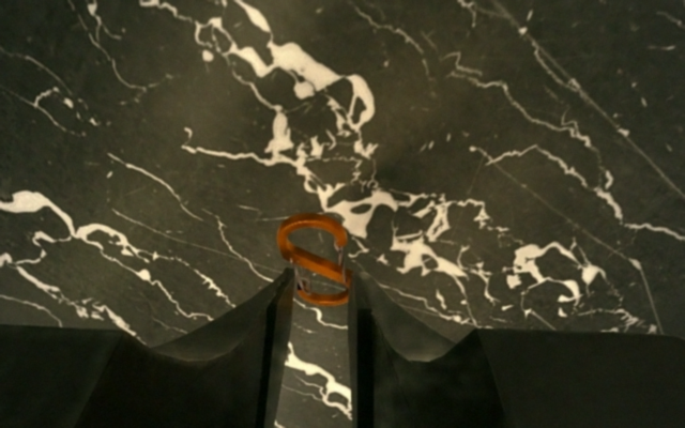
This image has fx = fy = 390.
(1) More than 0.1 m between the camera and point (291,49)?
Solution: yep
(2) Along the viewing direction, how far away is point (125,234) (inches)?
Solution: 8.2 in
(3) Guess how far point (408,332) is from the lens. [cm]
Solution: 8.7 cm
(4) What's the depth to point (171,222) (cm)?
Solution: 20.2 cm
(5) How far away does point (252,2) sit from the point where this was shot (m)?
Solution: 0.158 m
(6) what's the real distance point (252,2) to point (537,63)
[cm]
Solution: 11.6 cm
